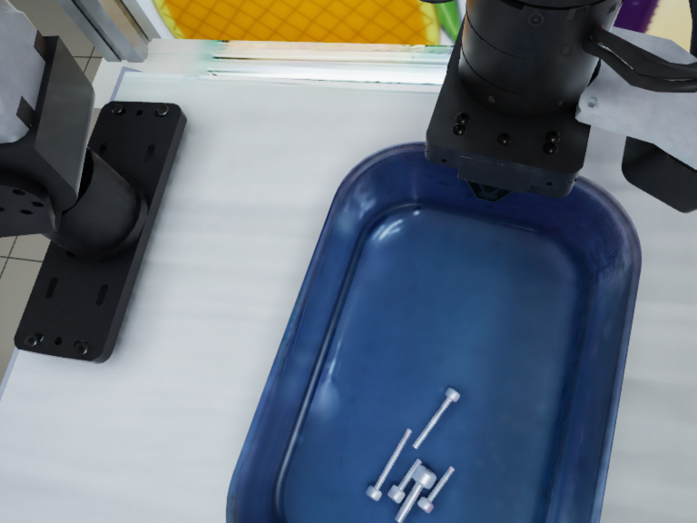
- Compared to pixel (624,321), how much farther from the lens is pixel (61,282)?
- Around 114 millimetres
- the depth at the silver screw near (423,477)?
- Around 300 millimetres
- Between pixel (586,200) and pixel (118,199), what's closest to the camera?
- Pixel (586,200)
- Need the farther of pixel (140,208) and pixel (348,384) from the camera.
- Pixel (140,208)
